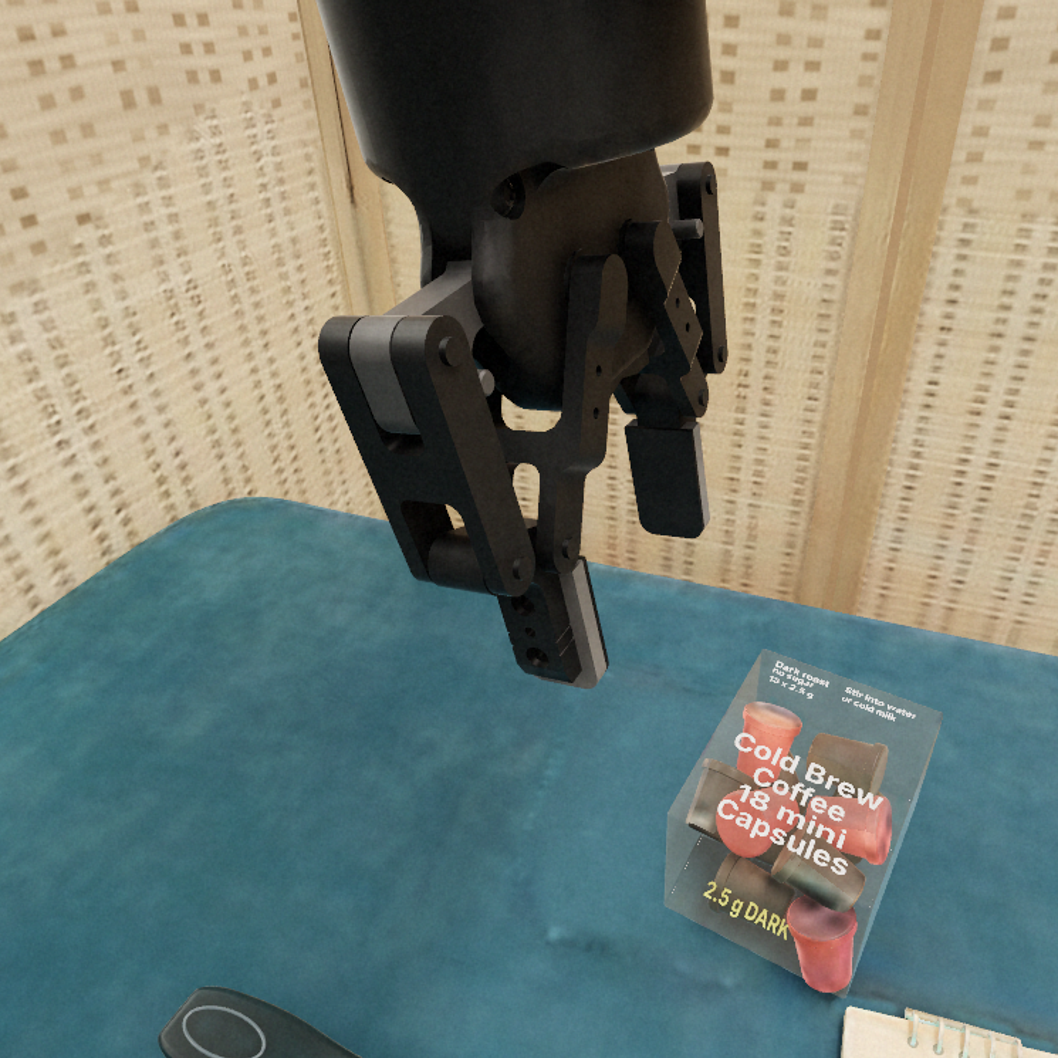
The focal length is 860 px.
Is the breadth of the clear box smaller than 2 inches? Reply YES or NO. Answer: NO
Determine the length of the clear box. No need to be exact. Answer: 5 inches
